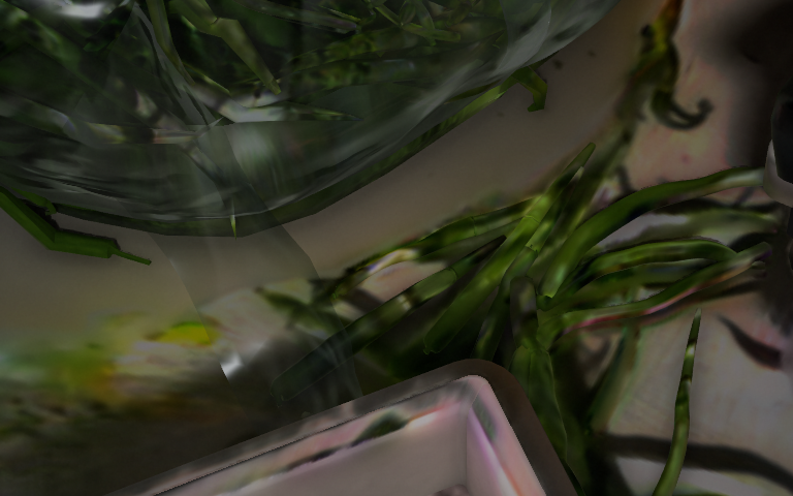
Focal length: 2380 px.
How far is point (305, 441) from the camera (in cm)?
95.2
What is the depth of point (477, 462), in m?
0.97
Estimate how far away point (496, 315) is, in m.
1.27
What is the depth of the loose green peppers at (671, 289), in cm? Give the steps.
Actual span ~ 14.0 cm
Opposite edges: (536, 338), (771, 254)
Span in pixels = sqrt((771 - 536)**2 + (338 - 254)**2) = 250 px
Depth = focal length * actual span / span in pixels = 2380 * 14.0 / 250 = 133.3 cm
